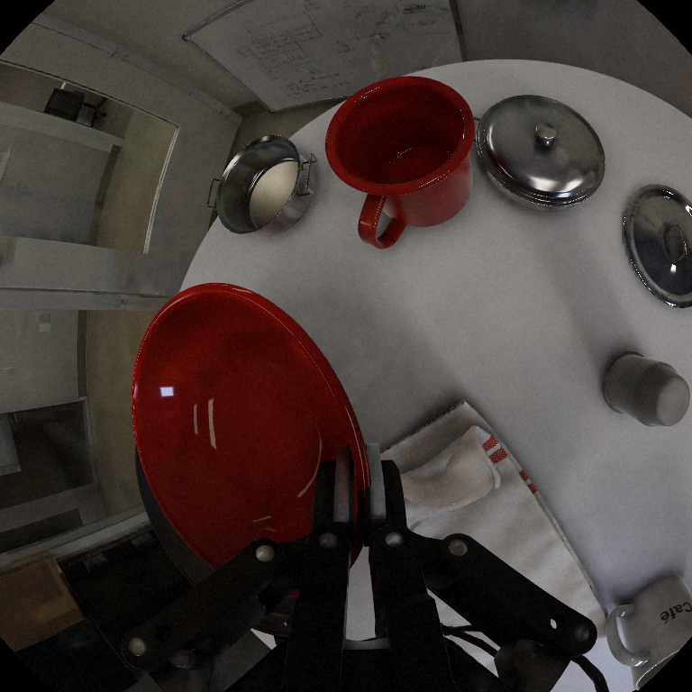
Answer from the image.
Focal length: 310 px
Please identify which of the small steel pan located at (513, 195) and the small shaker located at (634, 374) is nearest the camera. -> the small shaker
Please tell me the depth of the round steel lid located at (518, 132) as seen from the camera. Use centimetres. Roughly is fine. -> 16 centimeters
What distance is there between the small steel pan located at (513, 195) and the round steel lid located at (518, 132) in centimetres? Roughly is fine. -> 5 centimeters
Between the red mug located at (409, 172) and the spot at (253, 396), which is at greater depth? -> the red mug located at (409, 172)
Compute the depth of the spot at (60, 258) in camera coordinates. Use centimetres. Roughly is fine. -> 72 centimeters
Is the spot at (493, 497) at a shallower depth than the spot at (243, 110)? -> yes
Which one is less deep in the scene, the spot at (168, 497) or the spot at (523, 509)? -> the spot at (168, 497)
